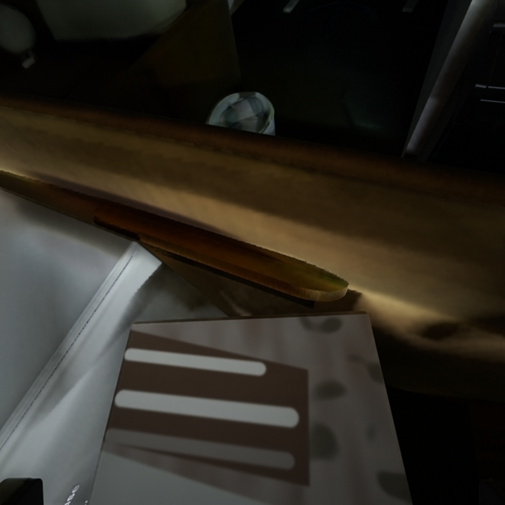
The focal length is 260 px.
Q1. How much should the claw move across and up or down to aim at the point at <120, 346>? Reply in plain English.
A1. In the wrist camera view, aligning the jaws with the point at <120, 346> takes a move of 46 mm left and 21 mm up.

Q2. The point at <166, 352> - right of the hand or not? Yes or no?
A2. no

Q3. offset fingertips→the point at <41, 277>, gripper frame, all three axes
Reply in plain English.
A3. In the tool frame, the point at <41, 277> is offset from the fingertips by 66 mm left, 46 mm up and 15 mm forward.

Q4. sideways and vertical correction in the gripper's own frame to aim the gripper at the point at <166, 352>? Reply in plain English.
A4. The sideways and vertical offset from the gripper's axis to the point at <166, 352> is 25 mm left and 26 mm up.

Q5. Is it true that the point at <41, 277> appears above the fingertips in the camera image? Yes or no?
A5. Yes.

